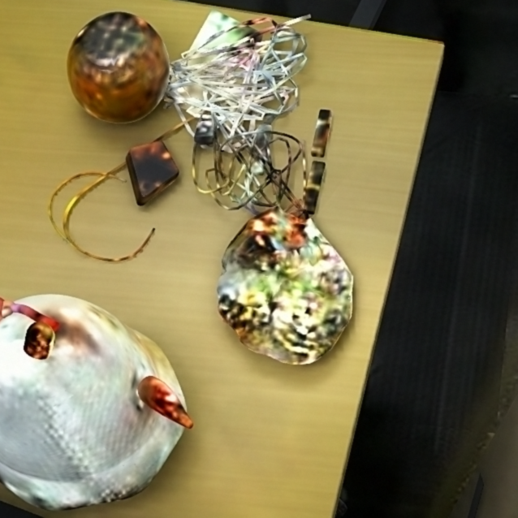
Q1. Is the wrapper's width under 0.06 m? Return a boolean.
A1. false

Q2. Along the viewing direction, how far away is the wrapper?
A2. 1.45 m

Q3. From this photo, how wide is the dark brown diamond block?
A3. 0.05 m

